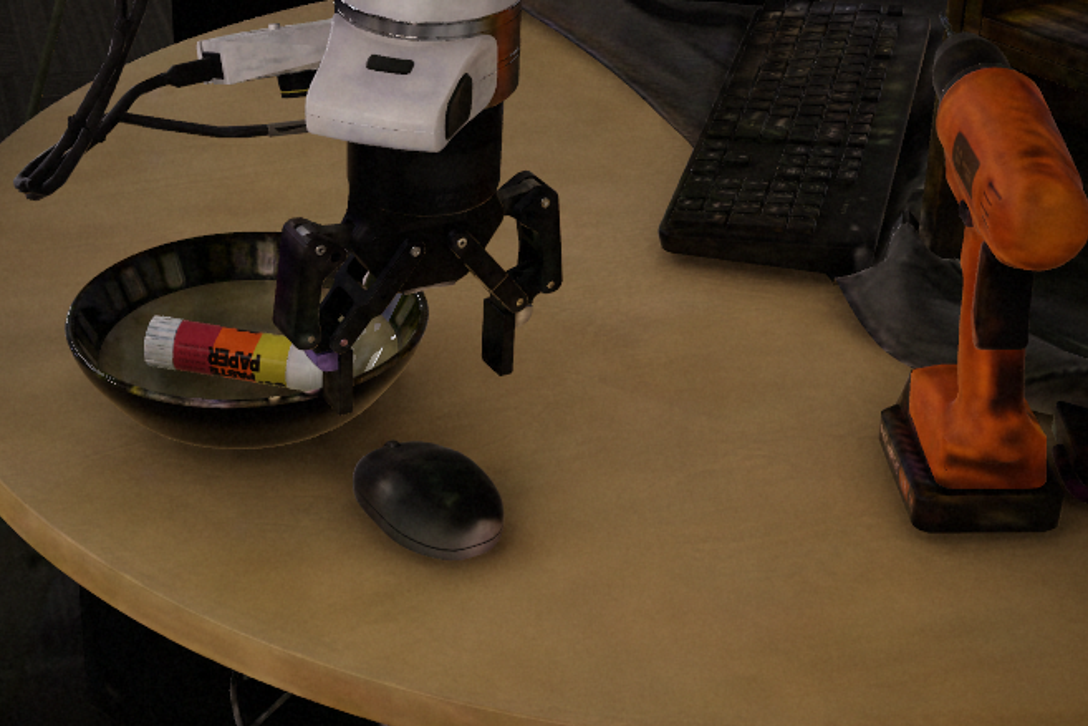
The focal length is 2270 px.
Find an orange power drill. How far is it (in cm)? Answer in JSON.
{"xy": [1022, 217], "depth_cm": 109.1}
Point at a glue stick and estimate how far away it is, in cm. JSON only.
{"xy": [240, 355], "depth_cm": 126.9}
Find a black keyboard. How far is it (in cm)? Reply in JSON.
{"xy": [812, 201], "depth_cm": 148.5}
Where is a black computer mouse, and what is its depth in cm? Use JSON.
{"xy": [413, 478], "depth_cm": 117.2}
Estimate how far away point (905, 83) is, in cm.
166.8
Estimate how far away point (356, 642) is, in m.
1.101
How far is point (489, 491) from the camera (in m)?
1.177
